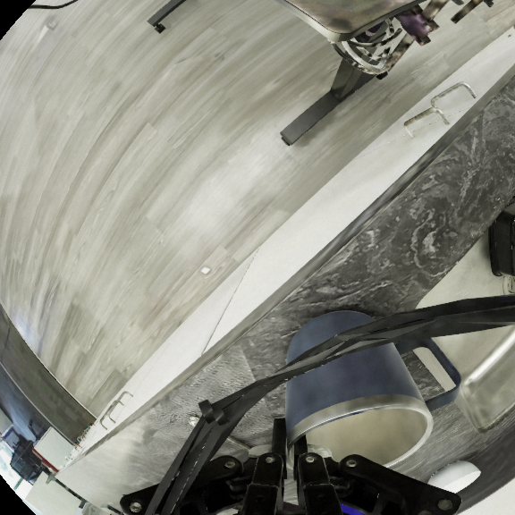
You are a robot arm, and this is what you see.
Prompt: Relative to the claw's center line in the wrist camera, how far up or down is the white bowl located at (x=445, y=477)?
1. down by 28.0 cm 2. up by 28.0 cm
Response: 1

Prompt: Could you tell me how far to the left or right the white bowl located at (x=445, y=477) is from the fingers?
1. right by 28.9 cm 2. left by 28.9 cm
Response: 1

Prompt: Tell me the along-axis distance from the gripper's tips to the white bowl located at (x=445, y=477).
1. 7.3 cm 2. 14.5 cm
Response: 2

